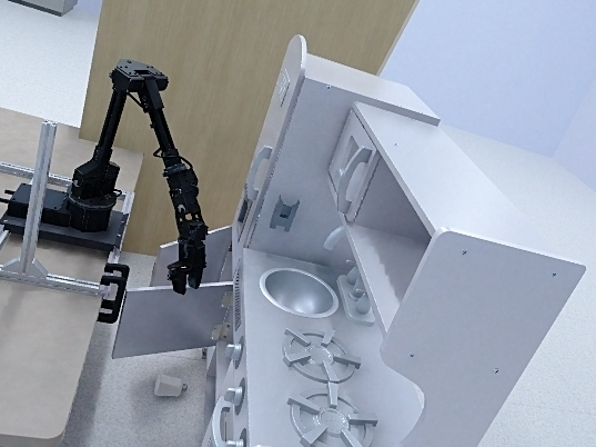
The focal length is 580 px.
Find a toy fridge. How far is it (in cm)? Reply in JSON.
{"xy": [258, 172], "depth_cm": 129.2}
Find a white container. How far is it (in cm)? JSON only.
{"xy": [168, 388], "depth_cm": 142.9}
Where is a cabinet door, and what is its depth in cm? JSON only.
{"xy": [153, 321], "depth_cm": 121.1}
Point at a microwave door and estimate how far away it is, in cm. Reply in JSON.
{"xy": [354, 166], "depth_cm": 96.3}
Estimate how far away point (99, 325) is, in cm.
159.1
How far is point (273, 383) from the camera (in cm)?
90.9
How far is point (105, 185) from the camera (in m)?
1.244
